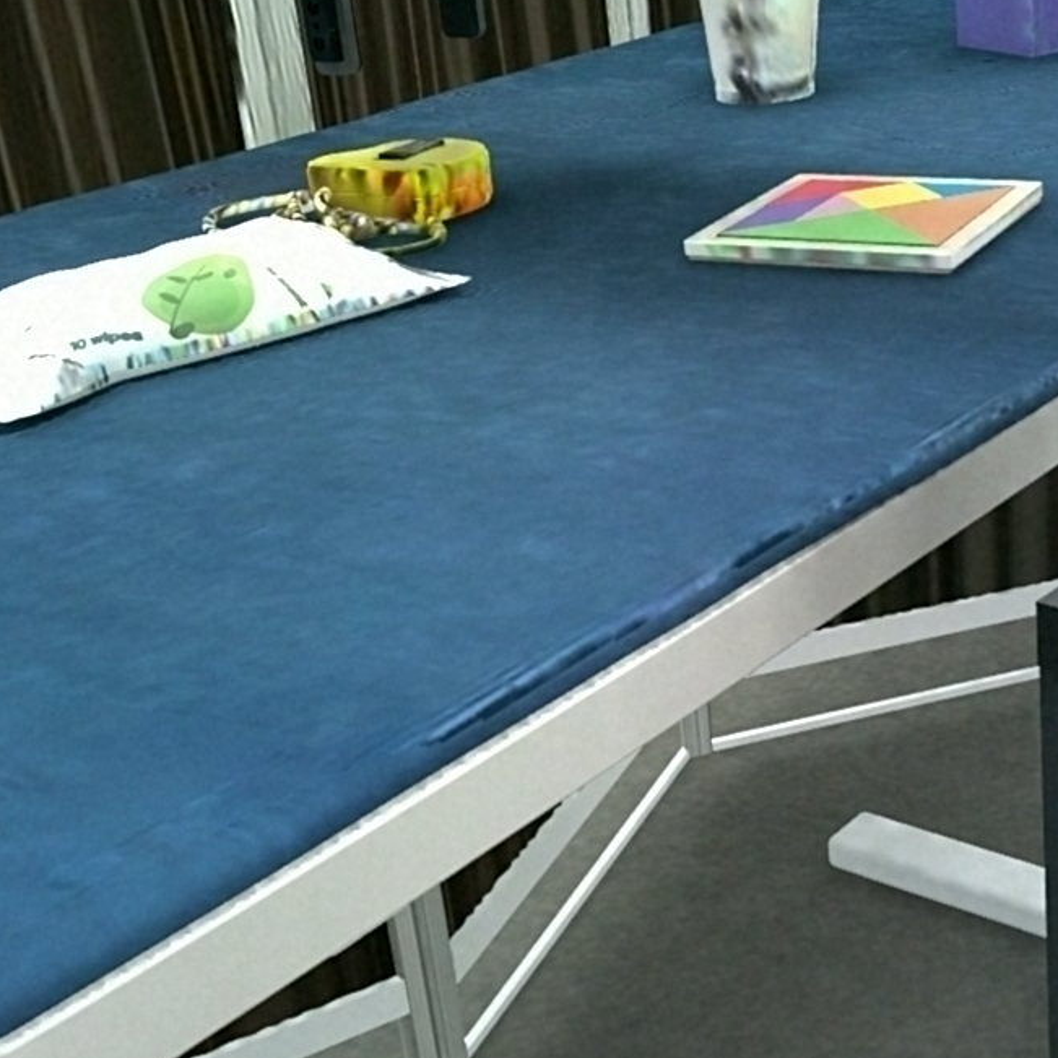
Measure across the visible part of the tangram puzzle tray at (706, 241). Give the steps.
Actual size ≈ 12.5 cm
Opposite edges: (721, 218), (1005, 227)
Size in the image = √((1005 − 721)² + (227 − 218)²) = 284 px
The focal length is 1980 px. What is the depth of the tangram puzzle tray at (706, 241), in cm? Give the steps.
Depth = focal length × actual size ÷ size in the image = 1980 × 12.5 ÷ 284 = 87.1 cm
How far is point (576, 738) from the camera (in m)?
0.502
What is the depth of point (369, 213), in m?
0.937
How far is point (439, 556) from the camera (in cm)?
56.2
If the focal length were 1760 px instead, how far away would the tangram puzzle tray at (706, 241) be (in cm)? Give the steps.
Depth = focal length × actual size ÷ size in the image = 1760 × 12.5 ÷ 284 = 77.5 cm
